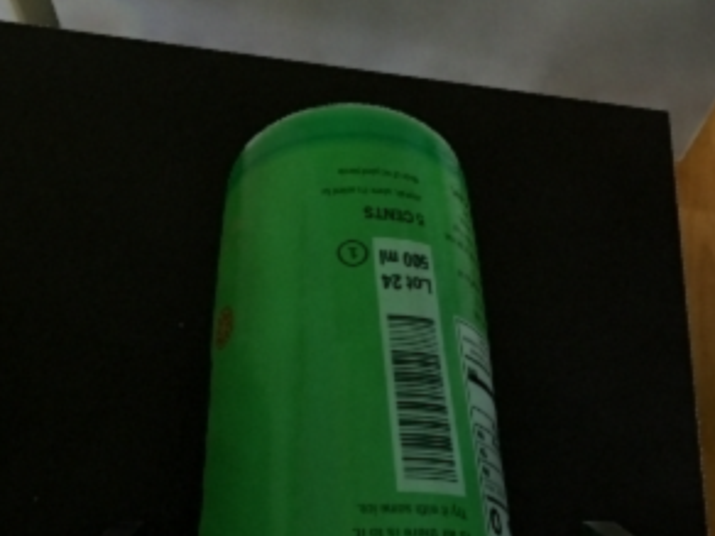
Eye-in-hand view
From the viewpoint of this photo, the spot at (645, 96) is thirty inches away.
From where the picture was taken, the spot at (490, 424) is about six inches away.
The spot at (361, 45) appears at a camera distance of thirty inches.
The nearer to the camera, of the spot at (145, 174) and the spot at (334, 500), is the spot at (334, 500).
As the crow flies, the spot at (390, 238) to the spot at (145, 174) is five inches.
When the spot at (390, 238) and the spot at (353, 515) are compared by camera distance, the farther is the spot at (390, 238).
